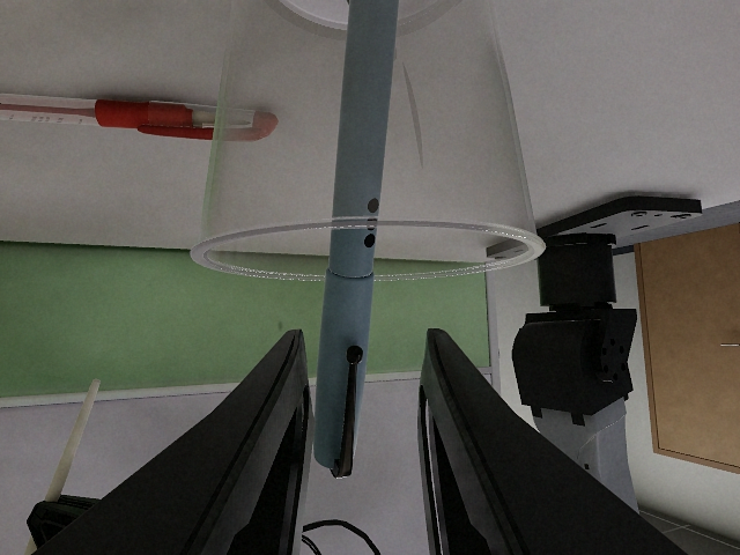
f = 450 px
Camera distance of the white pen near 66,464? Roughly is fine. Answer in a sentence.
It's 11 inches away.

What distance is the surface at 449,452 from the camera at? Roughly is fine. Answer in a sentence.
The camera is 3 inches from the surface at 449,452.

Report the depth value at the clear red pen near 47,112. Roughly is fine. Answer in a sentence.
The clear red pen near 47,112 sits about 7 inches away.

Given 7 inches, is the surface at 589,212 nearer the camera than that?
No.

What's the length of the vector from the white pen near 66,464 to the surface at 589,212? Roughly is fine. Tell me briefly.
Somewhere around 15 inches.

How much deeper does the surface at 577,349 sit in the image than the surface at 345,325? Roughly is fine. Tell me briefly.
Something like 9 inches.

